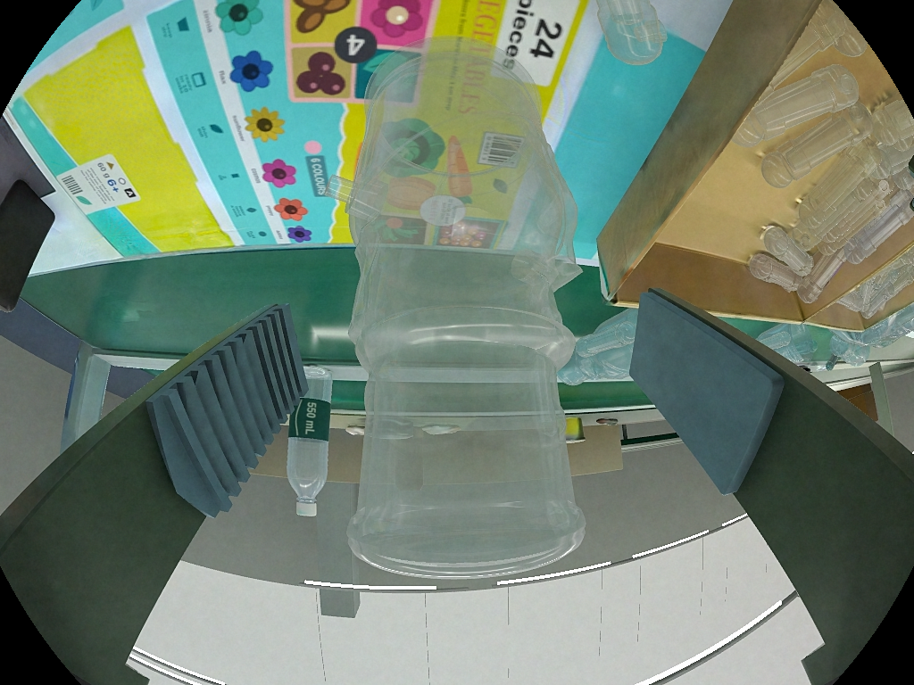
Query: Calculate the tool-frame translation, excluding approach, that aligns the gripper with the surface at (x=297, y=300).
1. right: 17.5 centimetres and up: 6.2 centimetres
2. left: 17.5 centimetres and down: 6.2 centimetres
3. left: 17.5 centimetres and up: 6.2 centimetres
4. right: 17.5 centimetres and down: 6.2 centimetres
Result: 2
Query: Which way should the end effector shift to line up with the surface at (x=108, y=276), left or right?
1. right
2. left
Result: 2
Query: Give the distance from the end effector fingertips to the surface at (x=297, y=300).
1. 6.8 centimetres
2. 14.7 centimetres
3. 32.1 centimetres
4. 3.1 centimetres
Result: 3
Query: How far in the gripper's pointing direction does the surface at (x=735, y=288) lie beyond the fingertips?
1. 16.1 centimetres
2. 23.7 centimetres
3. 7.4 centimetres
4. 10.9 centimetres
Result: 1
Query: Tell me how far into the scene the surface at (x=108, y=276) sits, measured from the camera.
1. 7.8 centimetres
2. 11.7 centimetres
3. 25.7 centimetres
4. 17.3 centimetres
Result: 3
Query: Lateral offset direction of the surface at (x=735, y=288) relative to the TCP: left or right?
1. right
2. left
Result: 1
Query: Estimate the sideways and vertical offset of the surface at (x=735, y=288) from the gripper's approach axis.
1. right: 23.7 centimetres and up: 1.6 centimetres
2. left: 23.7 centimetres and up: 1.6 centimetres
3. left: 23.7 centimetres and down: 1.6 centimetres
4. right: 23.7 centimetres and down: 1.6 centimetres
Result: 4
